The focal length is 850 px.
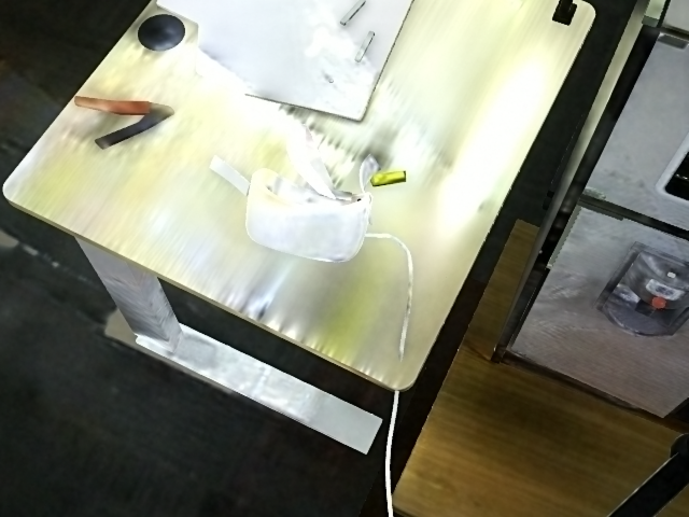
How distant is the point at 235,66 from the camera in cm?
137.8

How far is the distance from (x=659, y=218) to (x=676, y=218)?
0.020 m

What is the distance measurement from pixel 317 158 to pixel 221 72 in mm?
230

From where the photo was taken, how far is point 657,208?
954mm

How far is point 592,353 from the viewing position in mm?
1322

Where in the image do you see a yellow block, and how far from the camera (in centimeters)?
[379, 178], 127.7 centimeters

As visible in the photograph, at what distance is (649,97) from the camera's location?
0.815 metres

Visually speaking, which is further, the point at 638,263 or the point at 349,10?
the point at 349,10

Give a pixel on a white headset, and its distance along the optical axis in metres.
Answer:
(293, 210), 1.143 metres

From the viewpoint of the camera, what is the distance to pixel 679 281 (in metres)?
1.007

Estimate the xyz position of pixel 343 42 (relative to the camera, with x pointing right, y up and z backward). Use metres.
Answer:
(-0.001, 0.357, -1.400)

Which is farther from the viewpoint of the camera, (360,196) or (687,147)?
(360,196)

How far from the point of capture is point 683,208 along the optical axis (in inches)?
36.80

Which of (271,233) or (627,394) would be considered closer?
(271,233)

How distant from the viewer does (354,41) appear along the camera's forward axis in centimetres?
140.1

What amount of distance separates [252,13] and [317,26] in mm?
113

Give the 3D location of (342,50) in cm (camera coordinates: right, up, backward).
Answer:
(-0.3, 34.3, -139.3)

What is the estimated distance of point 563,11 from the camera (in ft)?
4.634

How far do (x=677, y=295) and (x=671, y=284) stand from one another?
2.7cm
